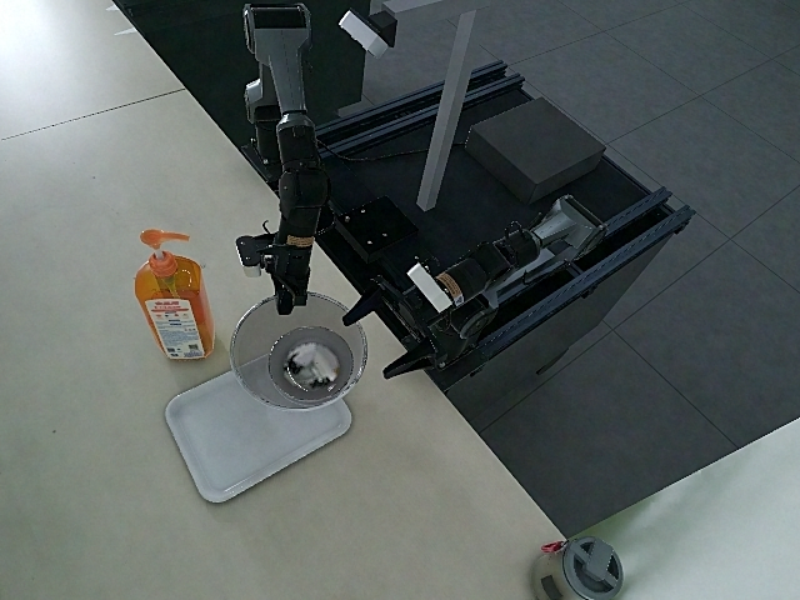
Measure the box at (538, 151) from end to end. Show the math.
True size ≈ 24.5 cm
Endpoints: (498, 115), (571, 181)
Apparent size = √((571 - 498)² + (181 - 115)²) = 98 px
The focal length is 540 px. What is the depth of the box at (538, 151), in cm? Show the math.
Depth = focal length · true size / apparent size = 540 · 24.5 / 98 = 135.0 cm
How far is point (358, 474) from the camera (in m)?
0.870
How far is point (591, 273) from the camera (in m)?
1.157
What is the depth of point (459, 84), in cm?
96.6
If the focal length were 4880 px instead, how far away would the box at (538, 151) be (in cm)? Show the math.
Depth = focal length · true size / apparent size = 4880 · 24.5 / 98 = 1220.0 cm
